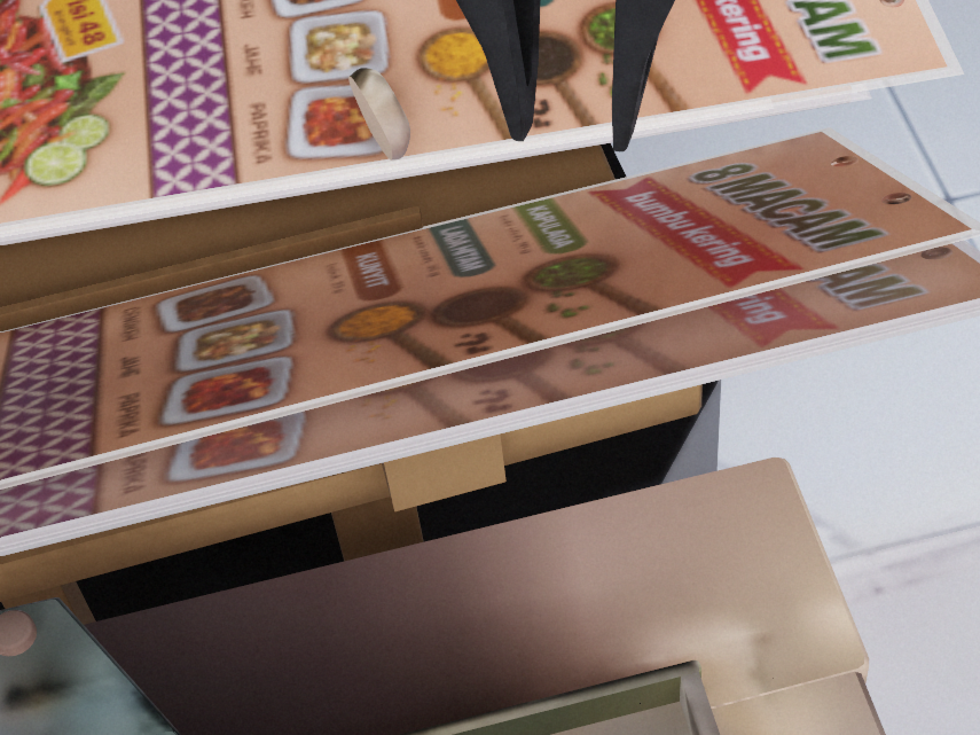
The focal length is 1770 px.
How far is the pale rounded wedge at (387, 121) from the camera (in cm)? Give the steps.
True size ~ 3.4 cm
Opposite edges: (360, 67), (404, 154)
Apparent size = sqrt((404 - 360)**2 + (154 - 67)**2) = 97 px
Depth = focal length * true size / apparent size = 1770 * 3.4 / 97 = 62.0 cm
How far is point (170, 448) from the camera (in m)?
0.485
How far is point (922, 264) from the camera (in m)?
0.519
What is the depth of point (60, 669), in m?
0.462
